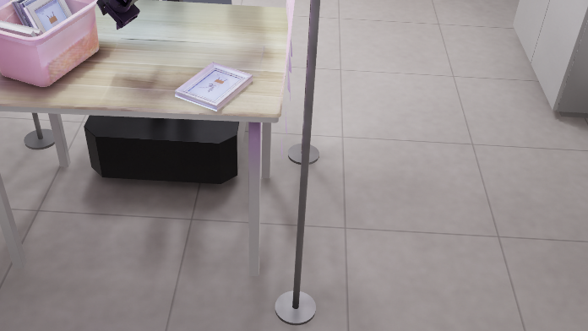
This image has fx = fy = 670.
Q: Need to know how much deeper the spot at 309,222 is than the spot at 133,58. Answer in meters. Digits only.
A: 0.52
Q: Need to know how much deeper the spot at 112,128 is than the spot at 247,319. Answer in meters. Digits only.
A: 0.39
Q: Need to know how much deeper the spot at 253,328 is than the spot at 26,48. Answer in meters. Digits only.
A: 0.35
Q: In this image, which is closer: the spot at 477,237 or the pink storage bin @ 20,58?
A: pink storage bin @ 20,58
